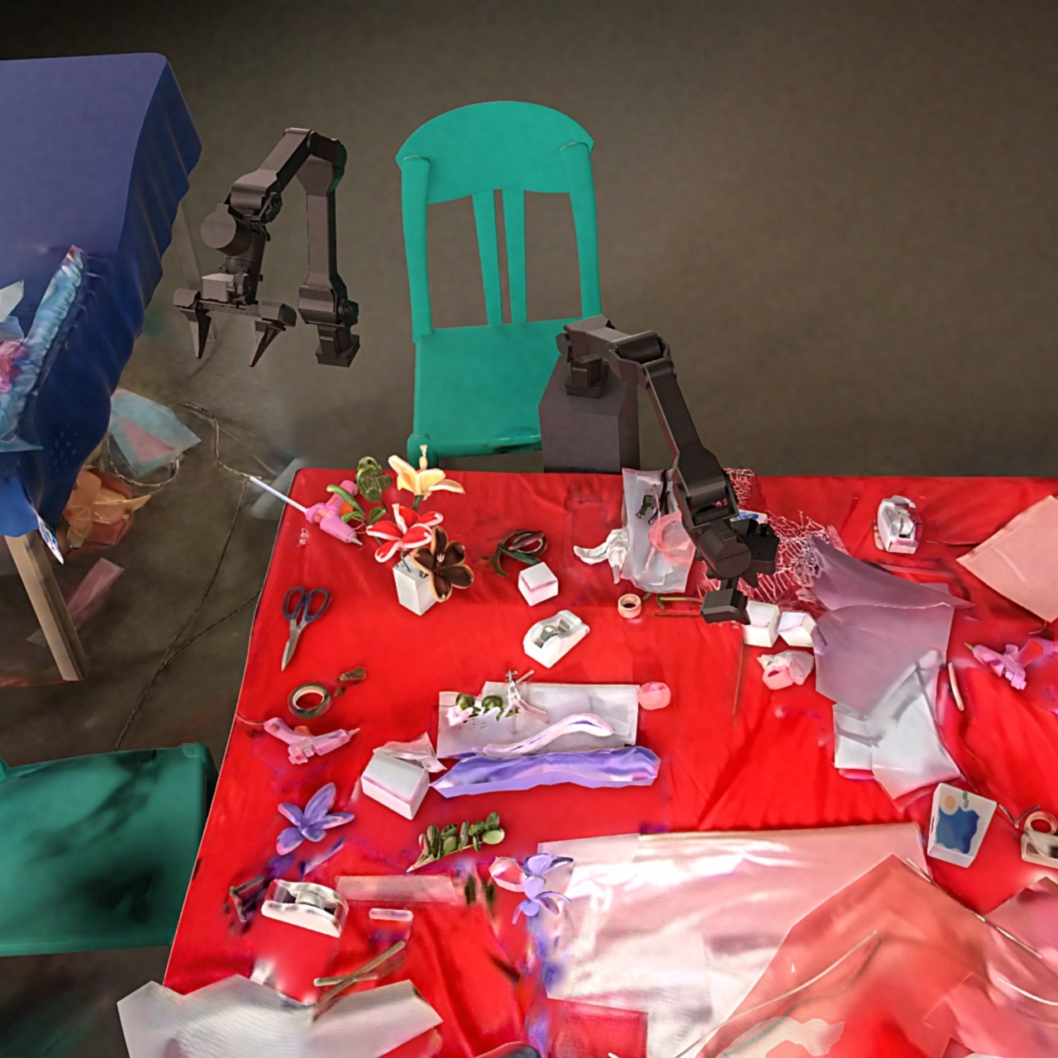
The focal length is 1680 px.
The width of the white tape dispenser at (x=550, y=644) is 6 centimeters.
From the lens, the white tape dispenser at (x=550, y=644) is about 260 centimeters away.
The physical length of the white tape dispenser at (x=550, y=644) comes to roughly 10 centimeters.
